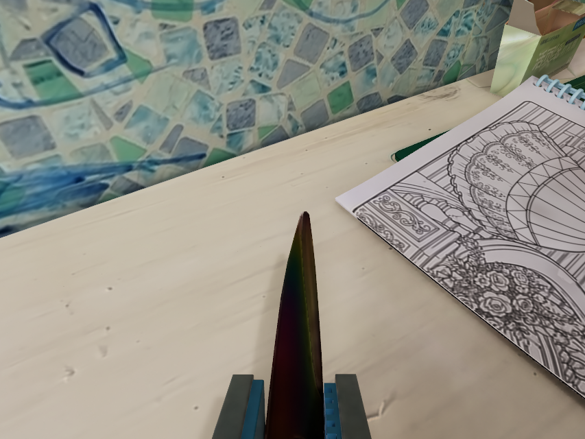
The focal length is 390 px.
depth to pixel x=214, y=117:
25.4cm
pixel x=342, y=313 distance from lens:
18.2cm
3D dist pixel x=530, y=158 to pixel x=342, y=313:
17.1cm
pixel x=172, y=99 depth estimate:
23.3cm
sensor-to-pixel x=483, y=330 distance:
17.4cm
